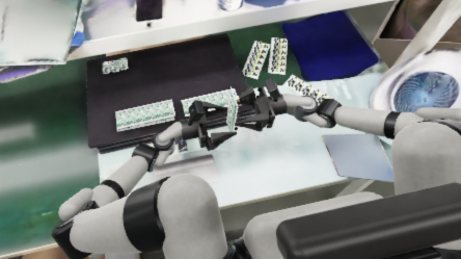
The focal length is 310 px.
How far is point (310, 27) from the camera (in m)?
1.28
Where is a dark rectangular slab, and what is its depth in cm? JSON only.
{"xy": [155, 9], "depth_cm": 75.6}
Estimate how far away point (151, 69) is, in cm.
113.1
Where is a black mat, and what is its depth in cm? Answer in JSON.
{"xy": [133, 85], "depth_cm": 109.4}
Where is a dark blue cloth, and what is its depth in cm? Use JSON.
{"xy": [317, 52], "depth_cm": 120.0}
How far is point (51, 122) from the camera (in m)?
1.10
